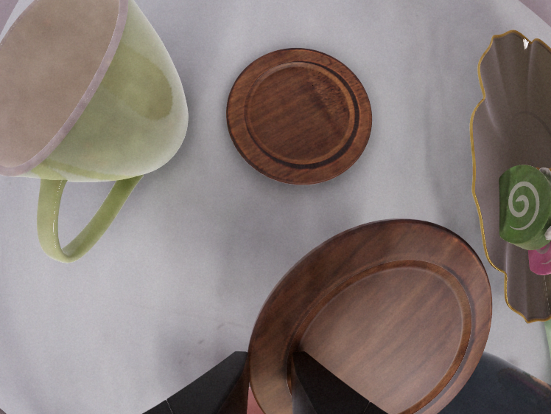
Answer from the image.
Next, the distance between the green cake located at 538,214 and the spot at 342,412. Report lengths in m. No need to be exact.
Roughly 0.18 meters in a straight line.
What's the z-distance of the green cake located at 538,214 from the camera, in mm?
Around 114 millimeters.
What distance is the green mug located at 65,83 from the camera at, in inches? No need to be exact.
Roughly 4 inches from the viewpoint.
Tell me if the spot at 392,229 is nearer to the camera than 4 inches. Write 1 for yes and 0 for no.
1
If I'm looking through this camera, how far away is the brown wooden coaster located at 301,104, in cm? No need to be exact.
Its depth is about 16 centimeters.
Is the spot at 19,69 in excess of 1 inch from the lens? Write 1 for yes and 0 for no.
1
